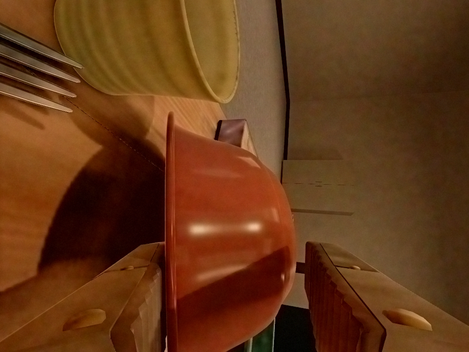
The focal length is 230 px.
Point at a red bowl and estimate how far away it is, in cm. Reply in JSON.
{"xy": [215, 192], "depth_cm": 10.3}
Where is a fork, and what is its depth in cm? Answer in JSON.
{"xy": [49, 53], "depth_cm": 10.2}
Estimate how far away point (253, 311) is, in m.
0.104
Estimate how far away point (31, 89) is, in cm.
10.9
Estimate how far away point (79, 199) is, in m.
0.134
